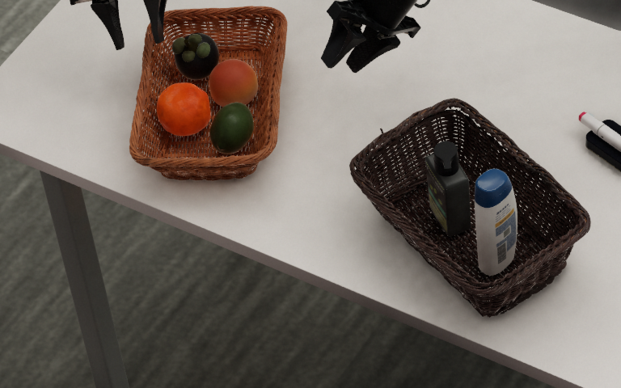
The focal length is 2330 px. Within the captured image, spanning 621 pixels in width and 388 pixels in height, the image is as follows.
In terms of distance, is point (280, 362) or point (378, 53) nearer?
point (378, 53)

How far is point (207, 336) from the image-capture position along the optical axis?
3.937m

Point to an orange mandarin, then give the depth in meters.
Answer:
(178, 113), 3.150 meters

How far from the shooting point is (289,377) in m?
3.866

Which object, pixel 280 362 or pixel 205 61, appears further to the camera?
pixel 280 362

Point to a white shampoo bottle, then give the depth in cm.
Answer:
(490, 242), 294.1 cm

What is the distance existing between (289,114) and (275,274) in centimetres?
82.4

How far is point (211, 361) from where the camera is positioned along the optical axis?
390.2 cm

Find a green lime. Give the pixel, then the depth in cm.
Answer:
(230, 128), 310.9 cm

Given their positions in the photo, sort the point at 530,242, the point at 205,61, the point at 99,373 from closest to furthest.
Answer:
the point at 530,242 → the point at 205,61 → the point at 99,373

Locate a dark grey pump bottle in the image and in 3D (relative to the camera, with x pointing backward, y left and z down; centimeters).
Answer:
(458, 221), at (-302.4, -19.2, 3.5)

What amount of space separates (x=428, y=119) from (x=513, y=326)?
0.310 meters

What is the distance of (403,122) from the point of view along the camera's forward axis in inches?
120.56

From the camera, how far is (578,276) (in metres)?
2.999

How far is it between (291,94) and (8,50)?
130.4cm

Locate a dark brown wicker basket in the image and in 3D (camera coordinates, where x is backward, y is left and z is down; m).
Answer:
(491, 299), at (-2.911, -0.226, 0.132)

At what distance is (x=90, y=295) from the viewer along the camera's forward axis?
11.775 ft

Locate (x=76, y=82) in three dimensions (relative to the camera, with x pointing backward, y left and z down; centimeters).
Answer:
(-330.5, 33.2, -15.9)

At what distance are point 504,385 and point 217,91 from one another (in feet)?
2.926

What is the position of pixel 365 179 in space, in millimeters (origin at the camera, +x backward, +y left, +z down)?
(-3011, -71, -19)

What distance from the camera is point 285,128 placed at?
3213 millimetres

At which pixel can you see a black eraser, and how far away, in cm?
(597, 144), 311.8 cm

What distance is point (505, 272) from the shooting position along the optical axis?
3003 millimetres
